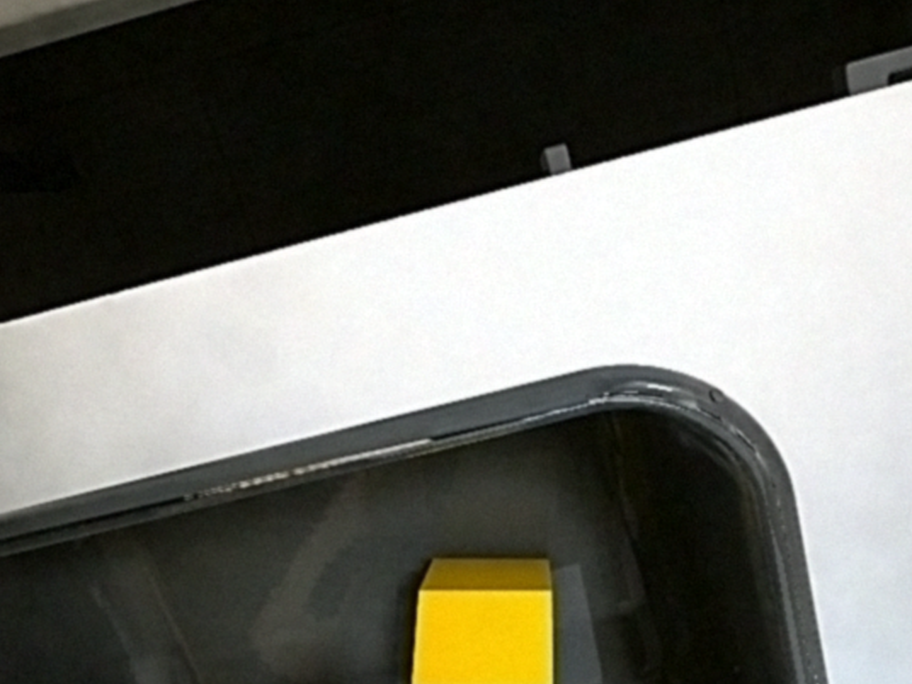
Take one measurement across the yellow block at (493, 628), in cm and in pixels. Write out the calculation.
Real size ≈ 4.1 cm
Opposite edges: (415, 628), (552, 628)
Size in the image = 552 - 415 = 137 px
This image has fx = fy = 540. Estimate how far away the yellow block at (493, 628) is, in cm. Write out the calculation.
Distance from the camera = focal length · real size / size in the image = 540 · 4.1 / 137 = 16.2 cm
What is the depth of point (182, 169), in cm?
64.2
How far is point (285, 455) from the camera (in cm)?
11.2
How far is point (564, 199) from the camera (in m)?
0.106
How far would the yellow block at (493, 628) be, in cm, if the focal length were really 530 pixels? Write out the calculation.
Distance from the camera = focal length · real size / size in the image = 530 · 4.1 / 137 = 15.9 cm
